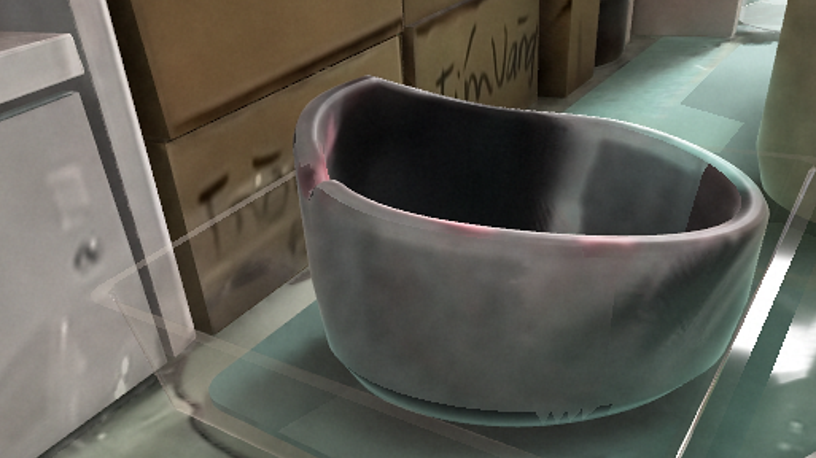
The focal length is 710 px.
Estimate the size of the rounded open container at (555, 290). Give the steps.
Actual size ≈ 7.7 cm
Edge pixels: (304, 228), (742, 308)
Size in the image = sqrt((742 - 304)^2 + (308 - 228)^2) = 445 px
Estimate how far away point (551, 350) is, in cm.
11.5
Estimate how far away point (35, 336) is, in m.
0.14
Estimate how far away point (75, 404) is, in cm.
15.3
